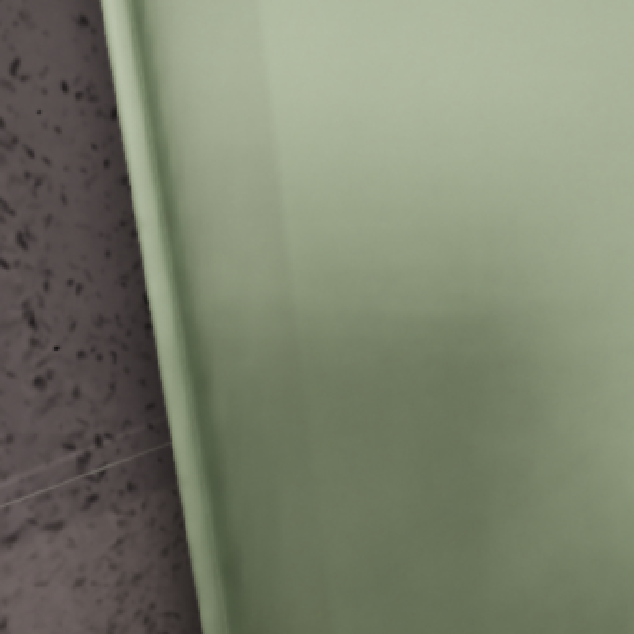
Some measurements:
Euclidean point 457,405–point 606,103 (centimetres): 7.5
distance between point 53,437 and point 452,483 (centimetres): 9.2
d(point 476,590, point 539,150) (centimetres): 10.7
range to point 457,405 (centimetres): 23.4
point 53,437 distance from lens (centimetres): 20.7
